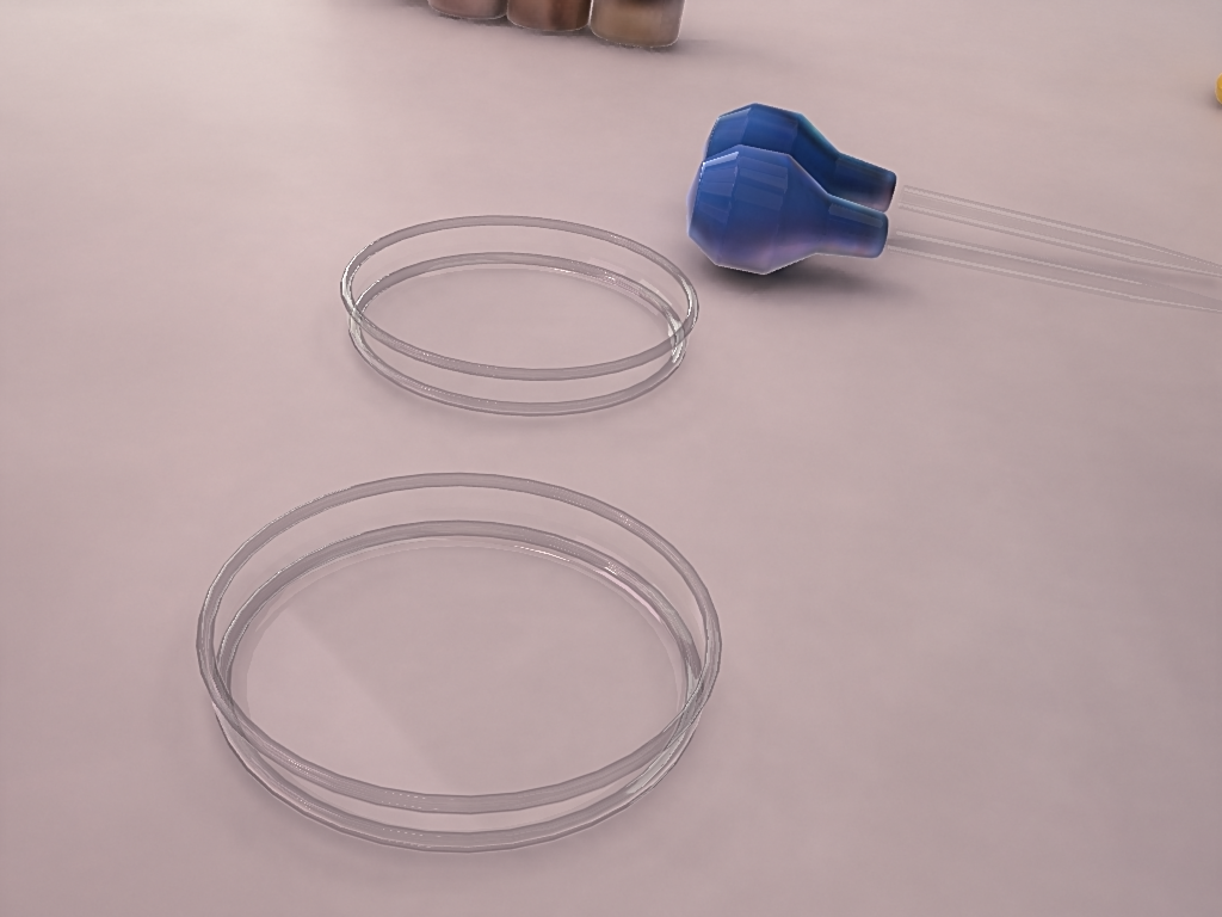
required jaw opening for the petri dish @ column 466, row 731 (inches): 3.3
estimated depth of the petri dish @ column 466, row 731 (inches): 9.1
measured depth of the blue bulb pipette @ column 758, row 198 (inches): 14.8
